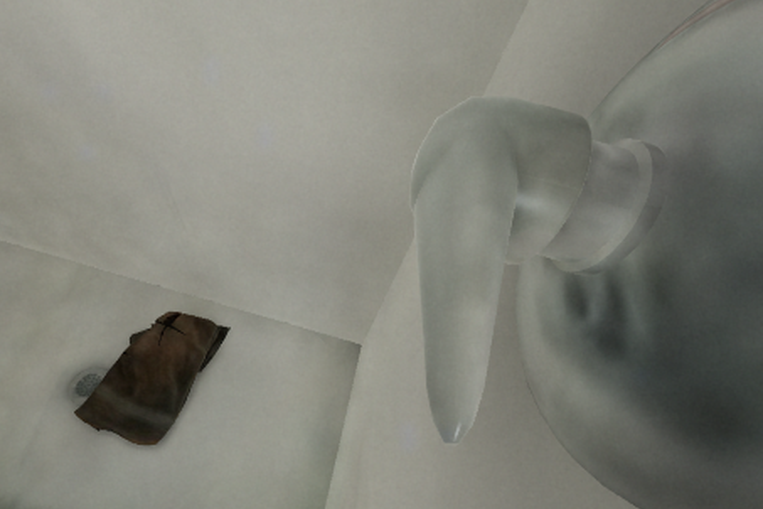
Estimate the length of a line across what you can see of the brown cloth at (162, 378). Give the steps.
Real size ~ 22.8 cm
Endpoints: (124, 350), (186, 396)
Size in the image = sqrt((186 - 124)**2 + (396 - 350)**2) = 77 px
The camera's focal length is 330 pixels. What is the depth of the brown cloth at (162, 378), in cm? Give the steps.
Distance from the camera = focal length * real size / size in the image = 330 * 22.8 / 77 = 97.7 cm
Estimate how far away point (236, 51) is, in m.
0.466
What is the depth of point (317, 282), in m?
0.906
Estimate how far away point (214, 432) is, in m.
0.960
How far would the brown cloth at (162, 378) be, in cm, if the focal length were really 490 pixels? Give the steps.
Distance from the camera = focal length * real size / size in the image = 490 * 22.8 / 77 = 145.1 cm
